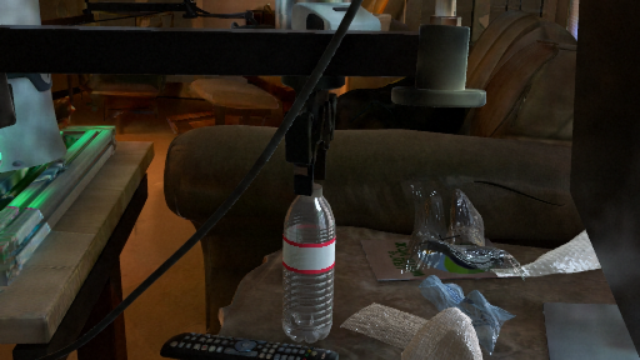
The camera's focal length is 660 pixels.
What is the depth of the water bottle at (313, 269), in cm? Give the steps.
Physical size ≈ 6.3 cm
Edge pixels: (282, 269), (333, 269)
Apparent size = 333 − 282 = 51 px
Depth = focal length × physical size / apparent size = 660 × 6.3 / 51 = 81.5 cm
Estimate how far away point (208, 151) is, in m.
1.278
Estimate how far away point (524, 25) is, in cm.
194.2
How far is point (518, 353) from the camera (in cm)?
81.7
